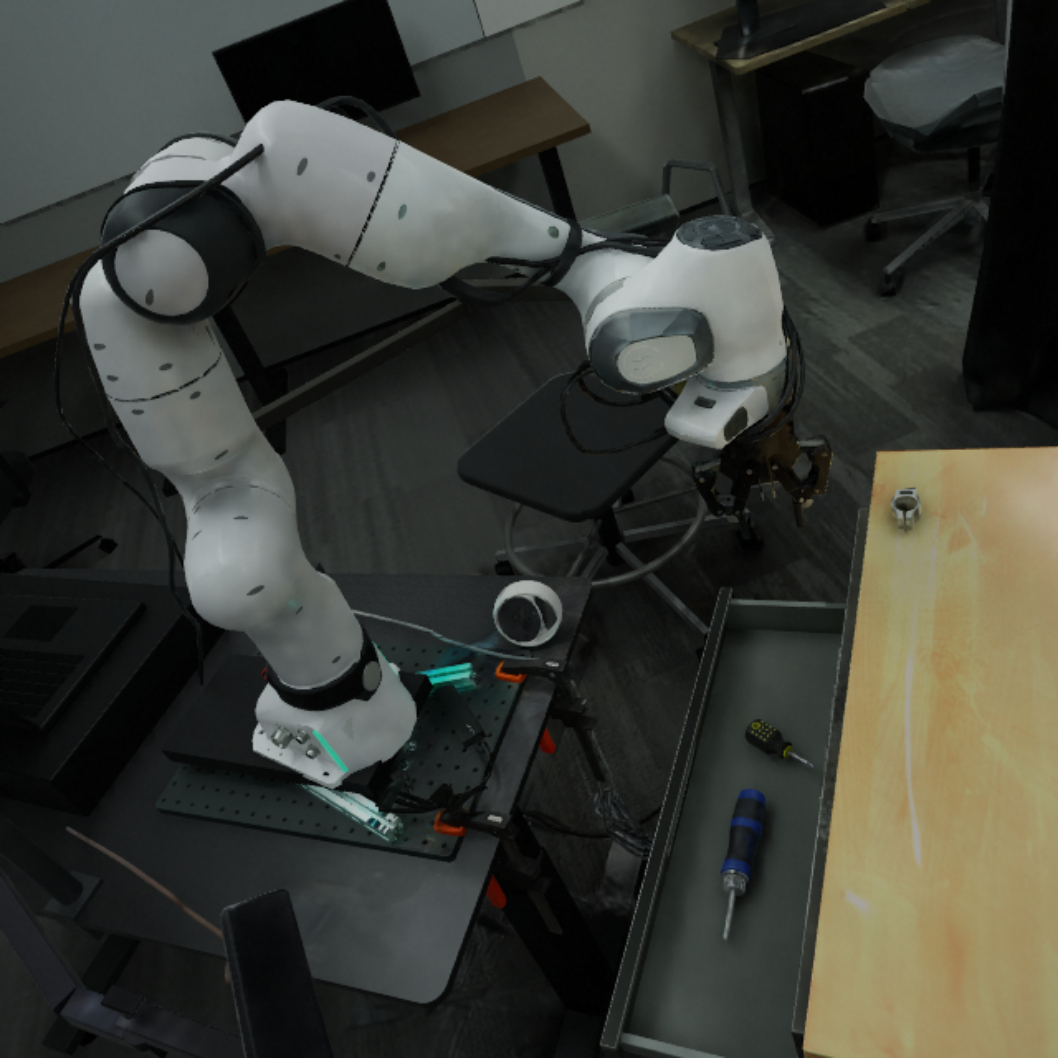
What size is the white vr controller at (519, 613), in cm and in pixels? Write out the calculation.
True size ≈ 9.2 cm
Opposite edges: (492, 613), (561, 613)
Apparent size = 561 - 492 = 69 px
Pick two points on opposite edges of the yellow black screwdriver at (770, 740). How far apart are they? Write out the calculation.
True size ≈ 9.4 cm
Opposite edges: (747, 725), (811, 768)
Apparent size = sqrt((811 - 747)^2 + (768 - 725)^2) = 77 px
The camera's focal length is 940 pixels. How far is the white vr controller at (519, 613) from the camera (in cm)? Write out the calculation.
Depth = focal length * true size / apparent size = 940 * 9.2 / 69 = 125.3 cm
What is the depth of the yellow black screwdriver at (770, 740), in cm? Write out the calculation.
Depth = focal length * true size / apparent size = 940 * 9.4 / 77 = 114.8 cm
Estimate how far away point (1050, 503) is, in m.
1.017
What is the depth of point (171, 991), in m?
1.897
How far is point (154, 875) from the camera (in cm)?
118.9
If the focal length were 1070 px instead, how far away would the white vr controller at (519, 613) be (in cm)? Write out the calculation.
Depth = focal length * true size / apparent size = 1070 * 9.2 / 69 = 142.7 cm
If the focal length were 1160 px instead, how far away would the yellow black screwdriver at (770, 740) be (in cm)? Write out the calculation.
Depth = focal length * true size / apparent size = 1160 * 9.4 / 77 = 141.6 cm
